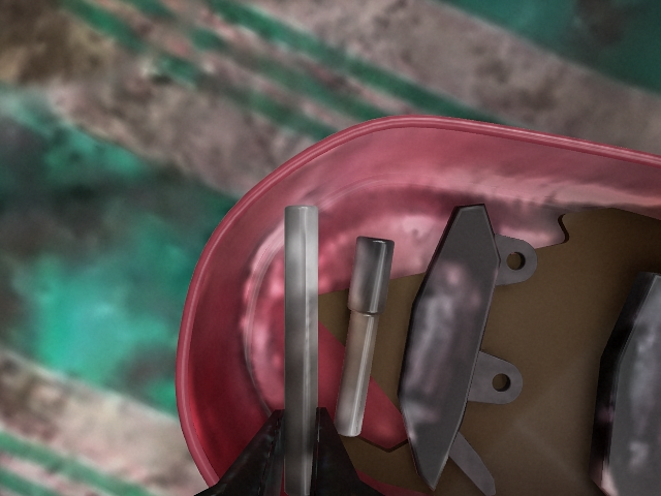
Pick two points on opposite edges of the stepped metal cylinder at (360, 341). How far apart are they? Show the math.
Physical span ≈ 6.2 cm
Opposite edges: (347, 435), (376, 237)
Apparent span = √((376 - 347)² + (435 - 237)²) = 200 px
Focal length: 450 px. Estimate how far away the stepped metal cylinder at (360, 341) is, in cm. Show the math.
Depth = focal length · physical span / apparent span = 450 · 6.2 / 200 = 13.9 cm
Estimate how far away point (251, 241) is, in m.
0.14
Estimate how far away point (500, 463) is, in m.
0.15
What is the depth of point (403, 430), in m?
0.15
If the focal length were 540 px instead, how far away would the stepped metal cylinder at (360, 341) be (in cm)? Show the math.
Depth = focal length · physical span / apparent span = 540 · 6.2 / 200 = 16.7 cm
